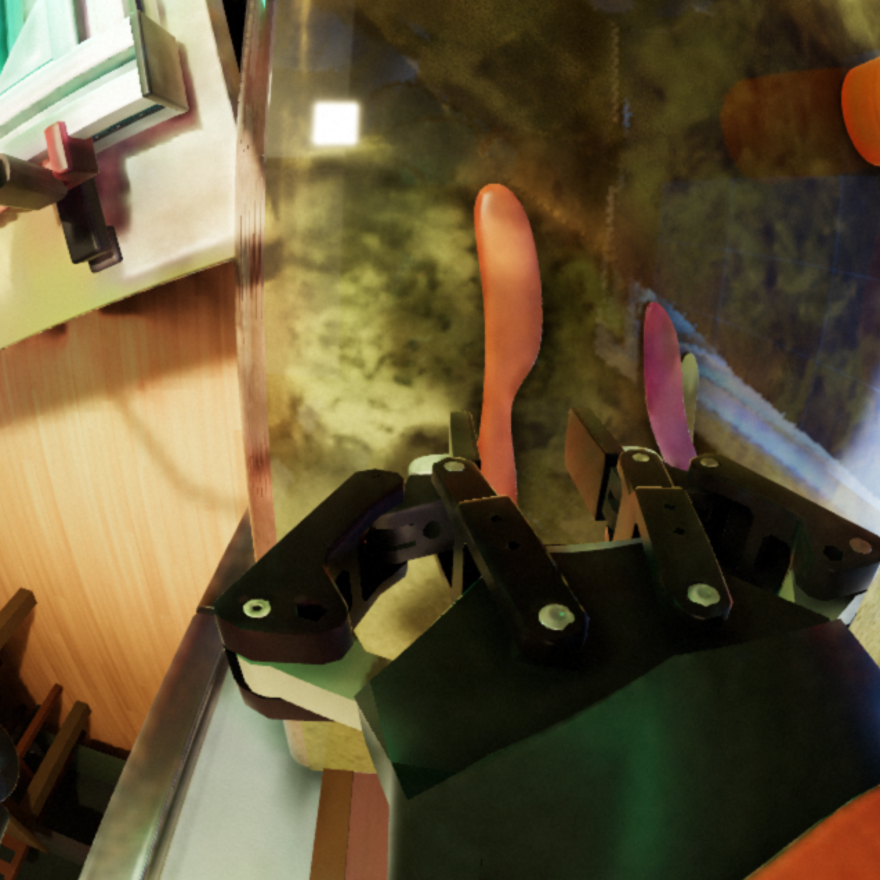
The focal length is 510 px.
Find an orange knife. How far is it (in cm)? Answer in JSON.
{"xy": [506, 271], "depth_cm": 18.6}
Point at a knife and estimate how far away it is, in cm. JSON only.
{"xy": [662, 362], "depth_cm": 19.7}
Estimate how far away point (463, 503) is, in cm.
10.0
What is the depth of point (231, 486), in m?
1.253
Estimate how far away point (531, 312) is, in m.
0.191
